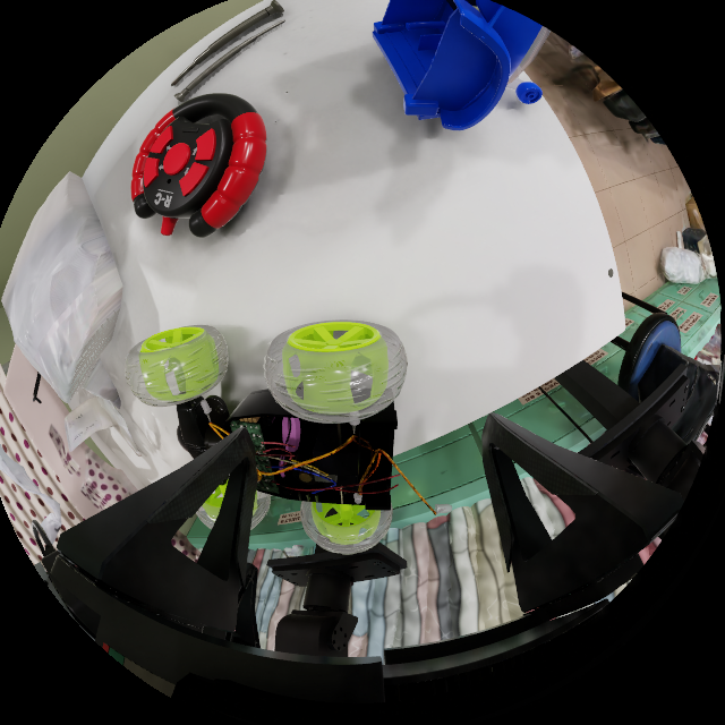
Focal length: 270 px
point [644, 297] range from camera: 37.4 inches
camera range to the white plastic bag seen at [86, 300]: 4.6 inches
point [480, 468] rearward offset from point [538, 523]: 32.0 inches
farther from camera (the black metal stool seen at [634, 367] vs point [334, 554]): The black metal stool seen at [634, 367]
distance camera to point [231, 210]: 4.5 inches
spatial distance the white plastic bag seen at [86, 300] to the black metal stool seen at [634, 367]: 37.7 inches
